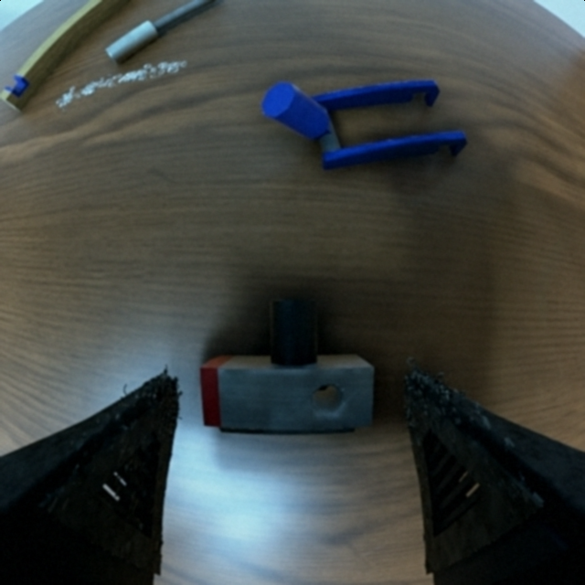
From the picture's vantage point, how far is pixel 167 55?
0.111 metres

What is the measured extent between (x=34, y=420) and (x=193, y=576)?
0.393ft

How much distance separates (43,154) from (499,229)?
0.246m

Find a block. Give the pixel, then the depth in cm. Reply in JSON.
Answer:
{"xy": [264, 387], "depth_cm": 7.4}

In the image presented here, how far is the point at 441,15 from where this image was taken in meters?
0.113

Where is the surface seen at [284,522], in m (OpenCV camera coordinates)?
(-0.003, 0.098, 0.094)

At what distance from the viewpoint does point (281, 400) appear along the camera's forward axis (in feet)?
0.243

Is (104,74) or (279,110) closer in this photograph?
(279,110)

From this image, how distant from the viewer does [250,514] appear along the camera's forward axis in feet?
0.309

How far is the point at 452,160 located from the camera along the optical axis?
0.341ft

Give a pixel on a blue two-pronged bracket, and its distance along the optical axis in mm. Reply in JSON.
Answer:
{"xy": [296, 112], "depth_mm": 78}

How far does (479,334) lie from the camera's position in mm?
98

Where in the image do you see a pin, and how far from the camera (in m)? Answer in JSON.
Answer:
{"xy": [126, 49], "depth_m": 0.104}

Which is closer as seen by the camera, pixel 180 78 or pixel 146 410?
pixel 146 410

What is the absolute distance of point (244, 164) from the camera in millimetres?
105

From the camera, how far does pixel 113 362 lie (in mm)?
100

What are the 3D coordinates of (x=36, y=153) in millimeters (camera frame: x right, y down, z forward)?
(-157, -86, 109)

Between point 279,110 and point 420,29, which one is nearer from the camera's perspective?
point 279,110

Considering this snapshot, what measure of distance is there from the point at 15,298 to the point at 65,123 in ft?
0.344

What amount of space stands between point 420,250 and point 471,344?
0.044 m
